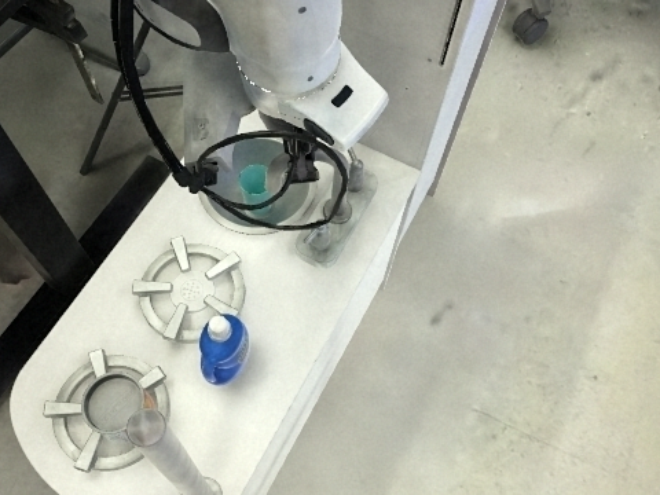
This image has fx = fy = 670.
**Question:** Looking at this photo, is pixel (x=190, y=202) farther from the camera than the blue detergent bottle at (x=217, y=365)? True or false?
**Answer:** true

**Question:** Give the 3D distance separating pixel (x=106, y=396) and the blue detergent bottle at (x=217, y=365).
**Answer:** ~12.1 centimetres

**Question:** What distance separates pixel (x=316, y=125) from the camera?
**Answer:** ~56.2 centimetres

